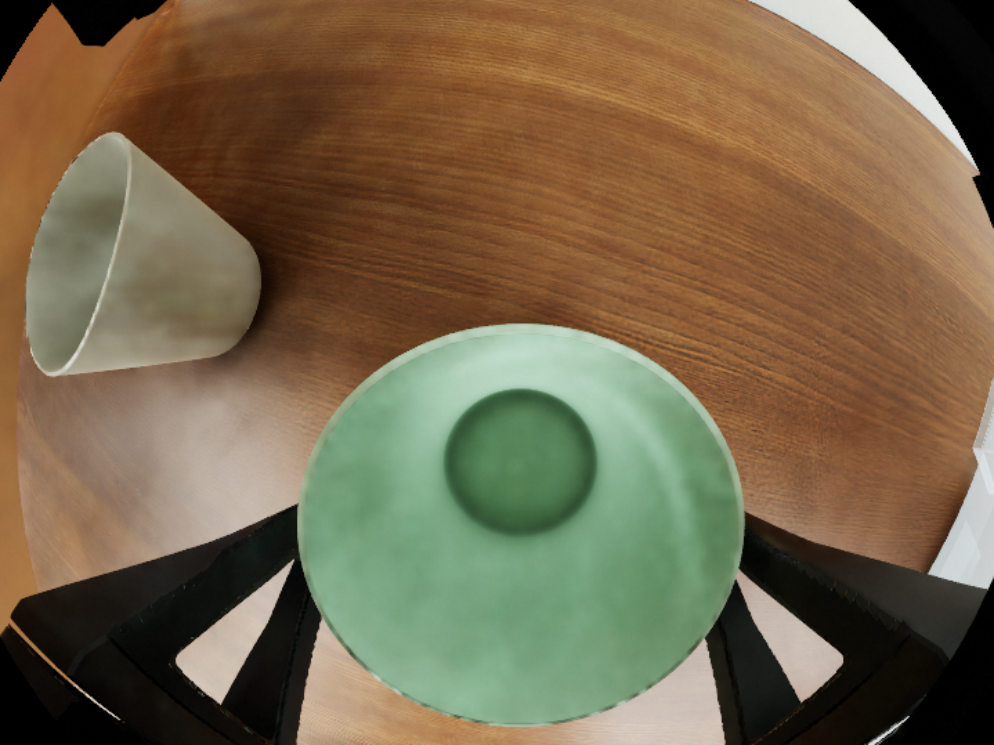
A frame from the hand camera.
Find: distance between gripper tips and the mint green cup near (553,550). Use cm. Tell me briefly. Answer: I'd put it at 3.7 cm.
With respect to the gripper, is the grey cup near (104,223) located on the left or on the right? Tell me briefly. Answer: My answer: left.
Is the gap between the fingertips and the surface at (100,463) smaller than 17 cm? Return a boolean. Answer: false
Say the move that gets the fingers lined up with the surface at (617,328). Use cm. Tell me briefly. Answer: Move 3.8 cm right and 3.2 cm up.
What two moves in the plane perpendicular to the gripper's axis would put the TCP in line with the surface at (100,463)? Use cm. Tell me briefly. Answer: Go 25.1 cm left and 3.9 cm down.
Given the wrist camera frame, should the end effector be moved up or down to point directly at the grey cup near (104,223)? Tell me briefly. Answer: Move up in the image.
